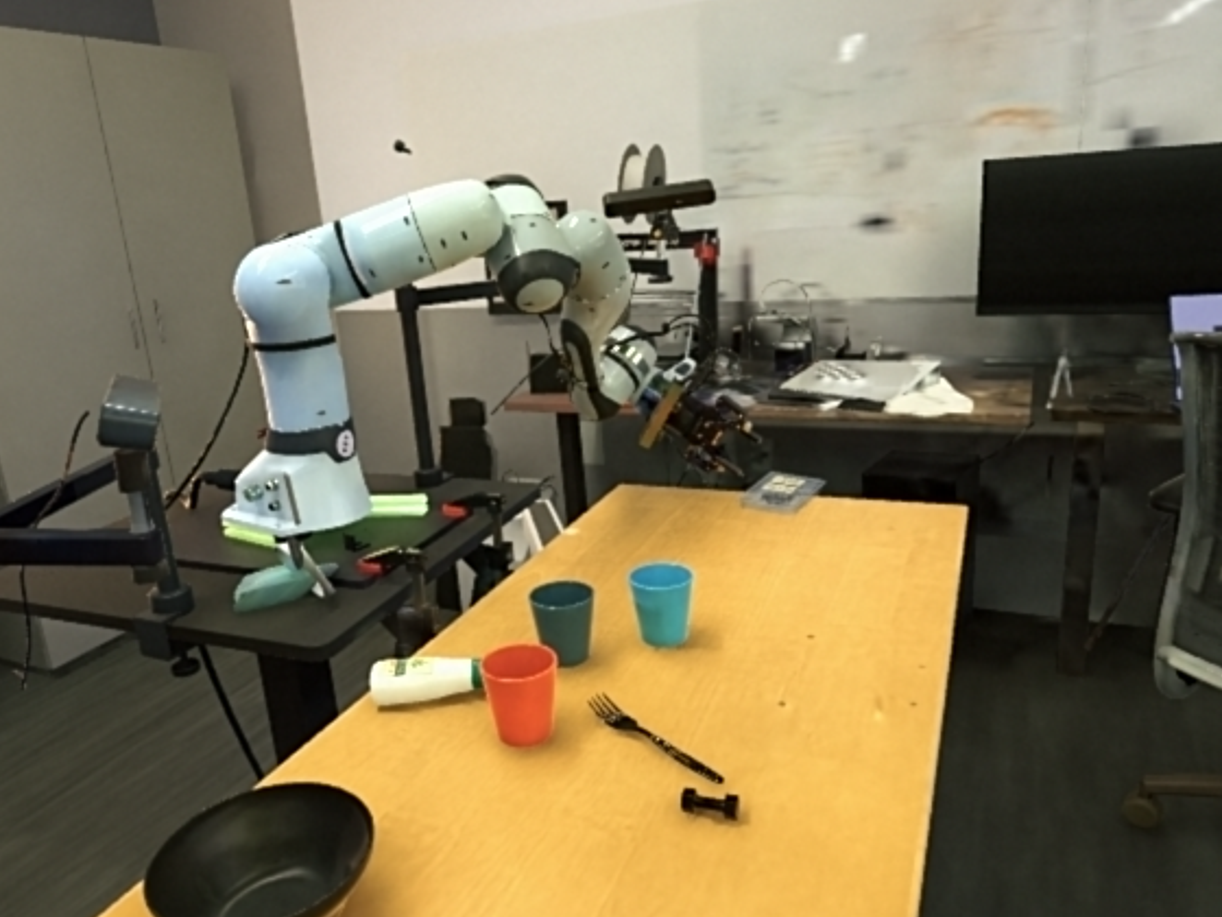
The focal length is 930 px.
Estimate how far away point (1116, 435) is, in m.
2.471
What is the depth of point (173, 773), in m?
2.255
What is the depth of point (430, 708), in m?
1.023
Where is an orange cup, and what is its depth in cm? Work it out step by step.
Position in the image: (531, 671)
Edge pixels: (518, 644), (518, 746)
Span in the image = 746 - 644 = 102 px
Physical span ~ 10.3 cm
Depth = focal length * physical span / span in the image = 930 * 10.3 / 102 = 93.9 cm
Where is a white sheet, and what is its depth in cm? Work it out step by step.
Position in the image: (834, 374)
Edge pixels: (794, 375), (909, 383)
Span in the image = sqrt((909 - 794)**2 + (383 - 375)**2) = 115 px
Physical span ~ 29.0 cm
Depth = focal length * physical span / span in the image = 930 * 29.0 / 115 = 234.5 cm
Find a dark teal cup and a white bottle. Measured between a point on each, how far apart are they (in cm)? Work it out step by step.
Dark teal cup: at (555, 625), depth ~ 105.9 cm
White bottle: at (444, 673), depth ~ 102.5 cm
Offset in the image plane ~ 13.2 cm
Depth offset = 105.9 - 102.5 = 3.4 cm
Distance = sqrt(offset in the image plane**2 + depth offset**2) = sqrt(13.2**2 + 3.4**2) = 13.6 cm
